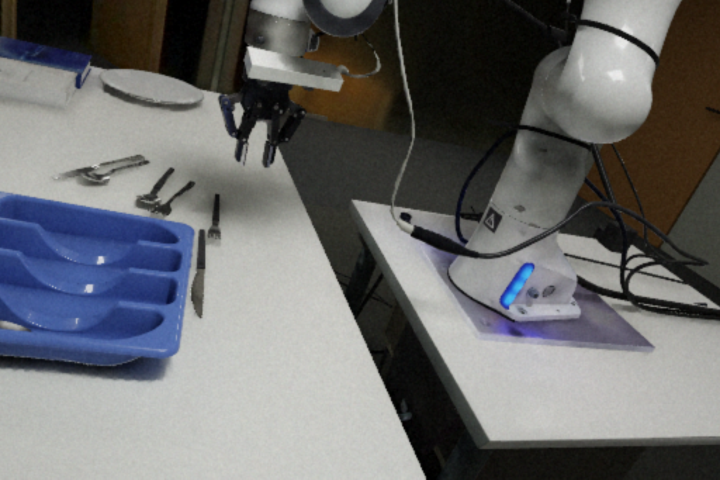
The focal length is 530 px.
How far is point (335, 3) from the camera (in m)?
0.613
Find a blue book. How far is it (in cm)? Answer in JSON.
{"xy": [4, 47], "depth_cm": 134.3}
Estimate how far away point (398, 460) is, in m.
0.555
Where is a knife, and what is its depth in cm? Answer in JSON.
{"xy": [198, 303], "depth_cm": 69.2}
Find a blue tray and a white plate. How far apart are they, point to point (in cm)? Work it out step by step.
Blue tray: pixel (63, 276), depth ~ 66.8 cm
White plate: pixel (173, 87), depth ~ 154.2 cm
Difference across the image ~ 47.4 cm
Depth difference = 154.2 - 66.8 = 87.4 cm
Total distance = sqrt(difference across the image**2 + depth difference**2) = sqrt(47.4**2 + 87.4**2) = 99.4 cm
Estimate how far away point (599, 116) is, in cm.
63.7
